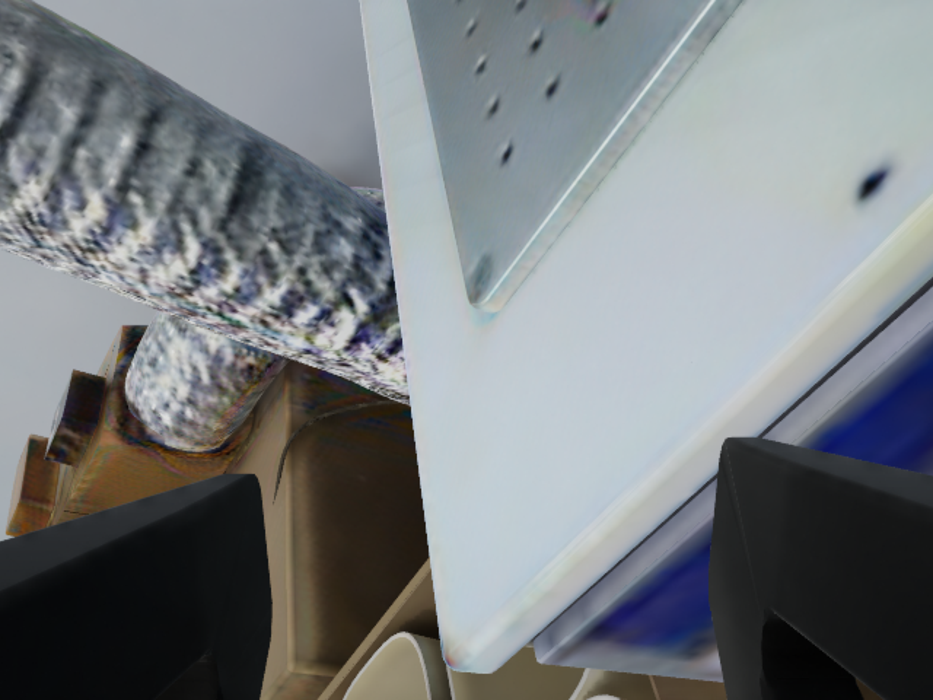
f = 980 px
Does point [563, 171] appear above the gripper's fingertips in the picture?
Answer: yes
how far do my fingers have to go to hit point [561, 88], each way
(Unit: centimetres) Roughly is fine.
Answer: right by 2 centimeters, up by 1 centimeter, forward by 21 centimeters
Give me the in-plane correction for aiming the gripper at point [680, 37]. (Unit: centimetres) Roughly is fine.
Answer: right by 4 centimeters, up by 3 centimeters
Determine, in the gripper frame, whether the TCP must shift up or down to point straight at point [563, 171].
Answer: down
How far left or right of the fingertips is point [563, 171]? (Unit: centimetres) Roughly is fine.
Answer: right by 2 centimeters
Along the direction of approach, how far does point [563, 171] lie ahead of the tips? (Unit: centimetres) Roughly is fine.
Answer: 19 centimeters
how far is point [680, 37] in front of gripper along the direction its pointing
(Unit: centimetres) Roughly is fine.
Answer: 17 centimeters
